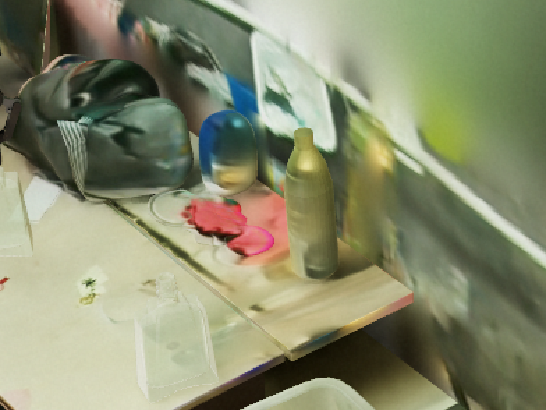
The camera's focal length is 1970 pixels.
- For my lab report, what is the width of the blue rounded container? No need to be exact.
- Approximately 0.1 meters.
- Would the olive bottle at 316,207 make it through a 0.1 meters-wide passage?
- Yep.
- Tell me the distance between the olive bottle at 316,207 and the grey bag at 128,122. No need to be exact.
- About 0.4 meters apart.
